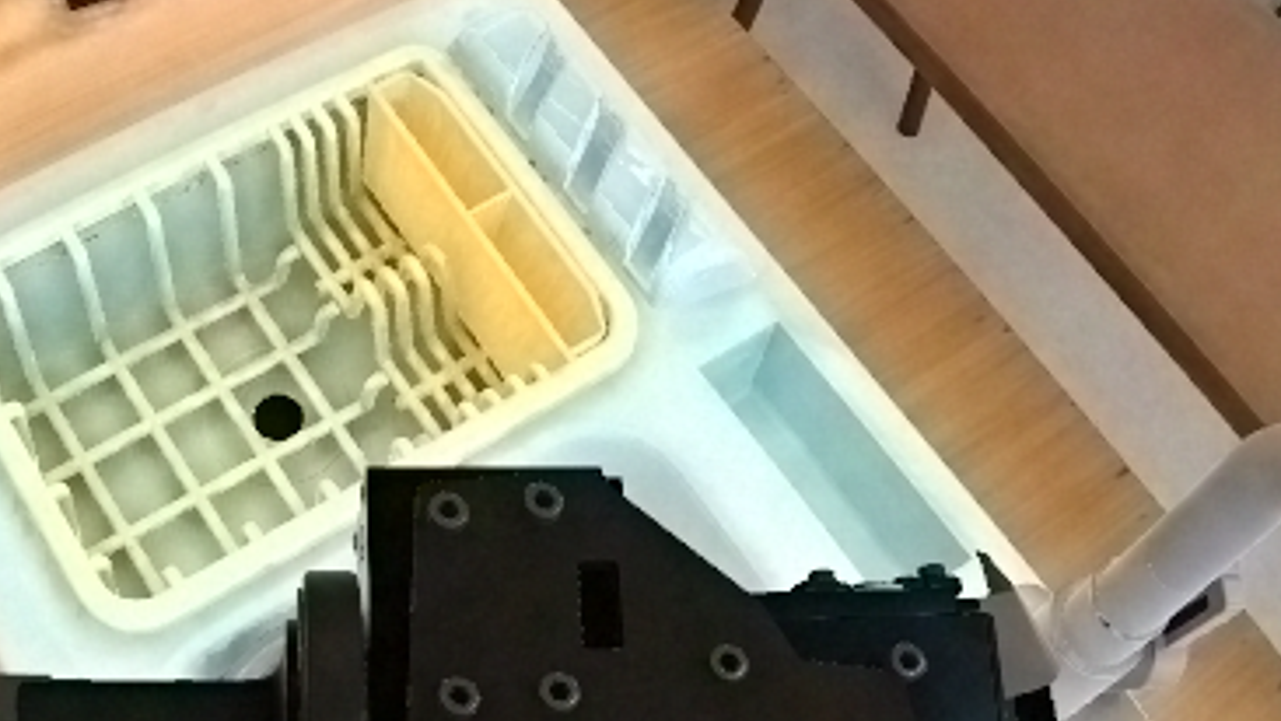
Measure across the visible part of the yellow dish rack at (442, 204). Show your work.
True size ~ 18.1 cm
Edge pixels: (6, 475), (536, 175)
Apparent size = sqrt((536 - 6)**2 + (475 - 175)**2) = 609 px
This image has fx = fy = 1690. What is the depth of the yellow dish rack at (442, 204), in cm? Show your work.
Depth = focal length * true size / apparent size = 1690 * 18.1 / 609 = 50.2 cm
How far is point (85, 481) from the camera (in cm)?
50.8
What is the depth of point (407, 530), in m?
0.208
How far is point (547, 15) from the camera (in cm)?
54.9
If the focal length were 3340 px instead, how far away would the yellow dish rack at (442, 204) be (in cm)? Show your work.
Depth = focal length * true size / apparent size = 3340 * 18.1 / 609 = 99.3 cm
